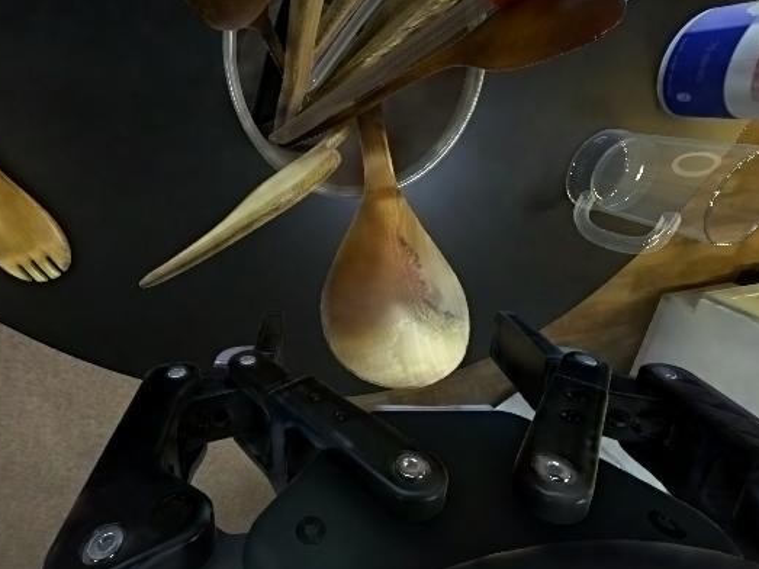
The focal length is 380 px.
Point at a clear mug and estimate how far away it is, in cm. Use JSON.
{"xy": [662, 177], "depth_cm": 35.9}
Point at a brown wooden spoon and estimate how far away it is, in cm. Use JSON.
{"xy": [598, 6], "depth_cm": 16.0}
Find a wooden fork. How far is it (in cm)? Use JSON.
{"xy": [35, 238], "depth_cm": 32.6}
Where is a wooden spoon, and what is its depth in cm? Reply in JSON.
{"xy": [407, 304], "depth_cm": 17.7}
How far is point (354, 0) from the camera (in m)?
0.213
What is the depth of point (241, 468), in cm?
157.4
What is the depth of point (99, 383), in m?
1.246
